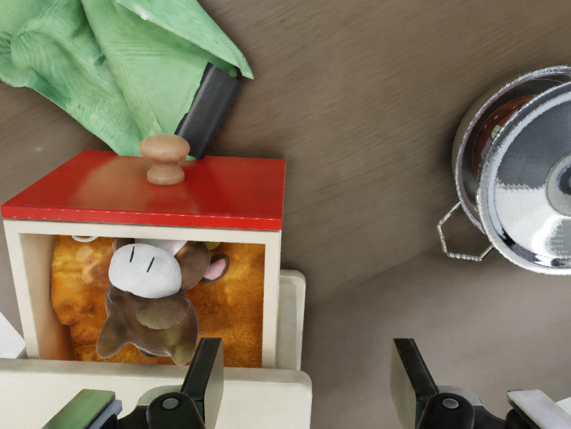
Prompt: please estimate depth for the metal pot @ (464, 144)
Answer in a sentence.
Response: The range from the camera to the metal pot @ (464, 144) is 0.267 m.

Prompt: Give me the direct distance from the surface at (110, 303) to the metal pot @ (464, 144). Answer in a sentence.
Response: The segment joining the surface at (110, 303) and the metal pot @ (464, 144) has a length of 0.191 m.

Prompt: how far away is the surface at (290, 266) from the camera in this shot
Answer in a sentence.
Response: By my estimate, the surface at (290, 266) is 0.325 m from the camera.

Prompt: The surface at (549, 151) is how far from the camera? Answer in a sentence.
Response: Relative to the camera, the surface at (549, 151) sits at a depth of 0.231 m.

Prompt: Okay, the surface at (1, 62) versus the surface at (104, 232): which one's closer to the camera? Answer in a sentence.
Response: In the depth comparison of the surface at (1, 62) and the surface at (104, 232), the closer one is the surface at (104, 232).

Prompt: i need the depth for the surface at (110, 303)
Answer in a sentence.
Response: The distance from the camera to the surface at (110, 303) is 0.220 m.

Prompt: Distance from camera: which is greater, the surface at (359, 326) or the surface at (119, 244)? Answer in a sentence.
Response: Of the surface at (359, 326) and the surface at (119, 244), the one with the larger depth is the surface at (359, 326).

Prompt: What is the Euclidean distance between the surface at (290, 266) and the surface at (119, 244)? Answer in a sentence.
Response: The segment joining the surface at (290, 266) and the surface at (119, 244) has a length of 0.128 m.

